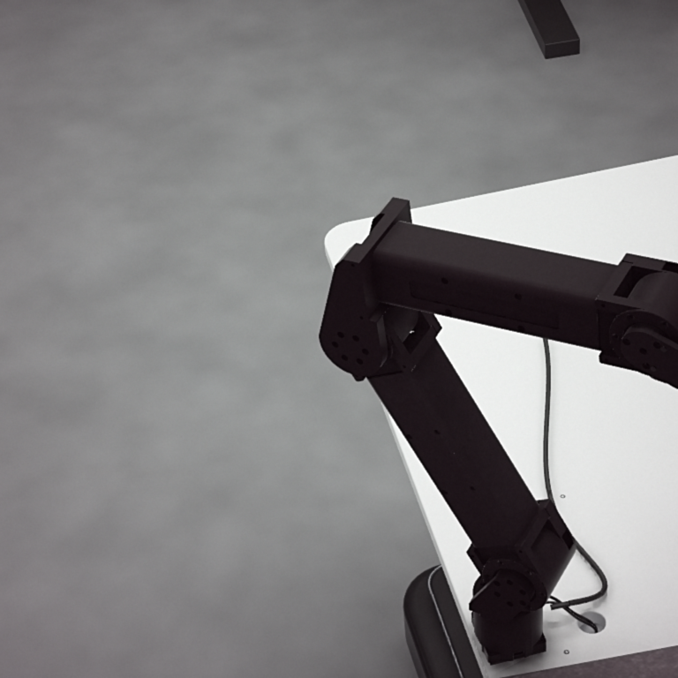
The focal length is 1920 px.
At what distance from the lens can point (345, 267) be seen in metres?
1.453

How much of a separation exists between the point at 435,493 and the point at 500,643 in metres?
0.218

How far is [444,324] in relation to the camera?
2036 millimetres

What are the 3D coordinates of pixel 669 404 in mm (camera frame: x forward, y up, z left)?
(1917, -66, -330)

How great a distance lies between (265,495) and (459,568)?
115.5 cm

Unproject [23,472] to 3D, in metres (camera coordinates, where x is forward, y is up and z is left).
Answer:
(2.985, -0.208, 0.490)

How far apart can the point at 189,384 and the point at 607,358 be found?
1.767m

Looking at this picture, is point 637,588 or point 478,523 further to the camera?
point 637,588

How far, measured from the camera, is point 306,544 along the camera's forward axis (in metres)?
2.825

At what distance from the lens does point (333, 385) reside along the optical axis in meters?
3.083

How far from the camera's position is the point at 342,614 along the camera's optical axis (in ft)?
8.914

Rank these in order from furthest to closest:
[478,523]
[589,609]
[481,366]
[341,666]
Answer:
[341,666] > [481,366] > [589,609] > [478,523]

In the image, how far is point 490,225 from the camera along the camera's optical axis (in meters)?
2.158

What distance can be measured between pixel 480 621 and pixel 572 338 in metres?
0.362

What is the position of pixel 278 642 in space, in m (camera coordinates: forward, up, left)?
(2.688, -0.424, 0.085)

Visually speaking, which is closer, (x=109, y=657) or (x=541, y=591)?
(x=541, y=591)

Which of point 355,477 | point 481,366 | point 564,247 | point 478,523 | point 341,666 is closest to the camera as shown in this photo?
point 478,523

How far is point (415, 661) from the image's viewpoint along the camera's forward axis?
101.57 inches

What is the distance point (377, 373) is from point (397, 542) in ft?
4.277

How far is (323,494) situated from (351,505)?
50 mm

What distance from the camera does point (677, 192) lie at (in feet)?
7.144

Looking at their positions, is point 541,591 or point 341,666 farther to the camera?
point 341,666

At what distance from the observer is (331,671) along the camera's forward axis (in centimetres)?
264.2
